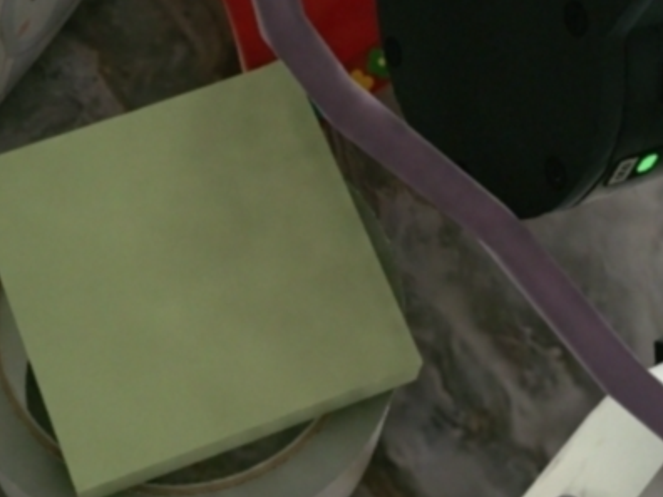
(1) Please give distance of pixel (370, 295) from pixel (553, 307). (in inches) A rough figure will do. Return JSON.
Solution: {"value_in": 5}
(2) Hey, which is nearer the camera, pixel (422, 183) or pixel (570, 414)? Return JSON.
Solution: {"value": "pixel (422, 183)"}
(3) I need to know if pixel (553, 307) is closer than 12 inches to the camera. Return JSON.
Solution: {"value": true}
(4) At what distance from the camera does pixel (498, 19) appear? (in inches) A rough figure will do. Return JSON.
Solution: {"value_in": 9}
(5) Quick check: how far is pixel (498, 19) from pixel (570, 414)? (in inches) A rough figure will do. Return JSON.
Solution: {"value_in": 7}
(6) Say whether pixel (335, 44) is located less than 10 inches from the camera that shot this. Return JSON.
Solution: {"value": false}
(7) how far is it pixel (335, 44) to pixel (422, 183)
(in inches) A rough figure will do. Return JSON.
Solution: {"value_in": 6}
